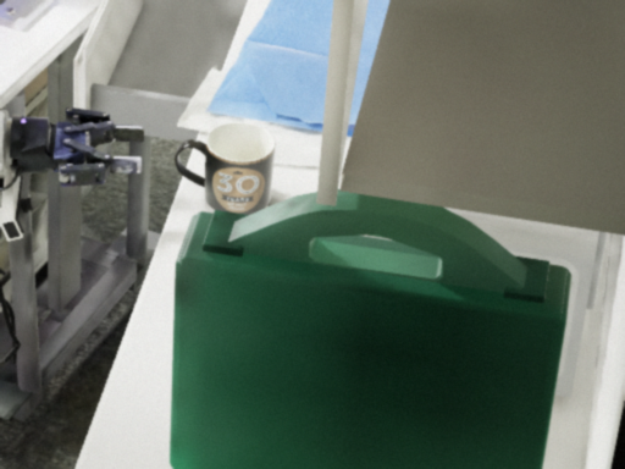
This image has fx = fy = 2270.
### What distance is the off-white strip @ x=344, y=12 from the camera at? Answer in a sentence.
Looking through the camera, the off-white strip @ x=344, y=12 is about 1.81 m away.

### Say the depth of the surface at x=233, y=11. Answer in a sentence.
The range from the camera to the surface at x=233, y=11 is 3.74 m.

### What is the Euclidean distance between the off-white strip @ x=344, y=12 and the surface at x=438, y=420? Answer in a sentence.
Measured in 3D, the distance from the off-white strip @ x=344, y=12 to the surface at x=438, y=420 is 0.43 m.

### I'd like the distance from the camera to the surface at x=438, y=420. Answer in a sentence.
The surface at x=438, y=420 appears at a camera distance of 2.05 m.

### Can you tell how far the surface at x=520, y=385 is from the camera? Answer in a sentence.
The picture puts the surface at x=520, y=385 at a depth of 2.00 m.

